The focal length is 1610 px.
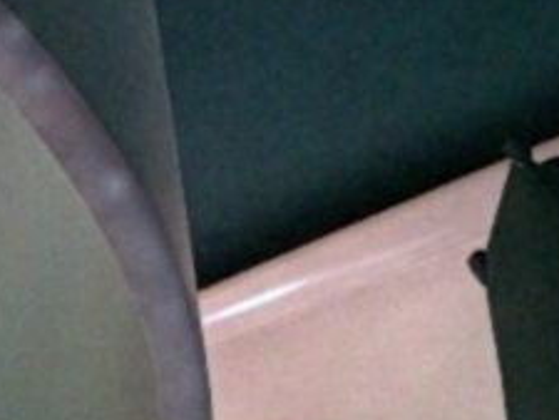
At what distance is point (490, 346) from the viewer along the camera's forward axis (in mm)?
260

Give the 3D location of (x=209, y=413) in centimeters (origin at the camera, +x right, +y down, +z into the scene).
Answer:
(-0.4, 1.2, 9.7)

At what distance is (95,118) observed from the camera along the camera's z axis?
0.265 ft

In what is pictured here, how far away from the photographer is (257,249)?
0.244m

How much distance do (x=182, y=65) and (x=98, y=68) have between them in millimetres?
133

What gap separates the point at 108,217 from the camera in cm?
8.4

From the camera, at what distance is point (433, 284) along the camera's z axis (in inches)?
9.79

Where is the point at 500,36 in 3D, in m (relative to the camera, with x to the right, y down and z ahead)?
(0.029, -0.023, 0.219)

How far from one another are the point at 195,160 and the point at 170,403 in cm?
13.6

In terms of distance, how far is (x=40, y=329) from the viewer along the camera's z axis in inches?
5.73

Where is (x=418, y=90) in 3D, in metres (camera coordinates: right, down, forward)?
(0.019, -0.016, 0.224)

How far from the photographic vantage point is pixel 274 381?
0.860 feet

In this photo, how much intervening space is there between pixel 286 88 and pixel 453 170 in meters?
0.029

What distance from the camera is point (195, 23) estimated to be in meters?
0.213

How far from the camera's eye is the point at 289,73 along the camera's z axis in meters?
0.220

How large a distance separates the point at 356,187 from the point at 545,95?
0.030 metres
